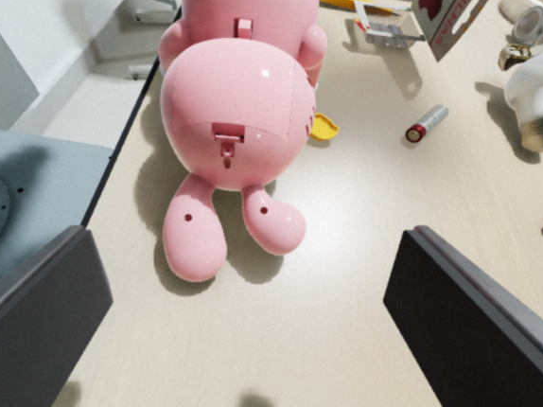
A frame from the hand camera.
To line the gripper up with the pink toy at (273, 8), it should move 1.3 cm right and 8.3 cm up.
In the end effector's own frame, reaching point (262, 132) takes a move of 0.6 cm right, 2.8 cm up and 6.6 cm forward.
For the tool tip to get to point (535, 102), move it 25.2 cm right, 2.9 cm up and 19.0 cm forward.
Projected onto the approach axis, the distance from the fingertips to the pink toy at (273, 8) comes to 11.1 cm.
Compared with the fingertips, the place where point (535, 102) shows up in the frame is higher.
